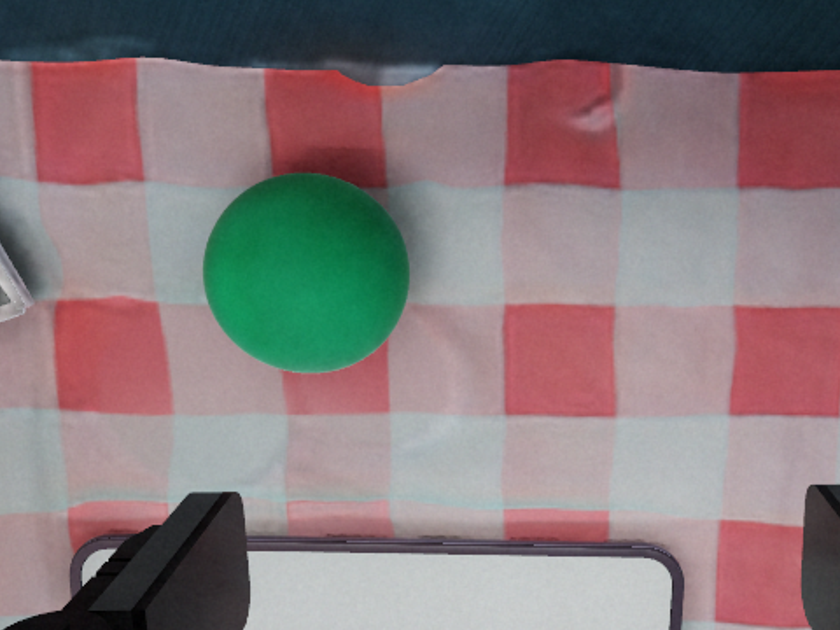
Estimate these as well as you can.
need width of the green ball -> 61mm.
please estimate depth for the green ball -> 271mm.
